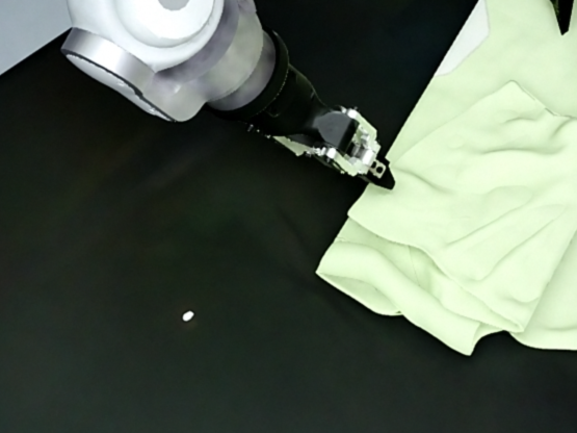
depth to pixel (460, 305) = 1.28m
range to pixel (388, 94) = 1.38m
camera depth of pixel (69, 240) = 1.32m
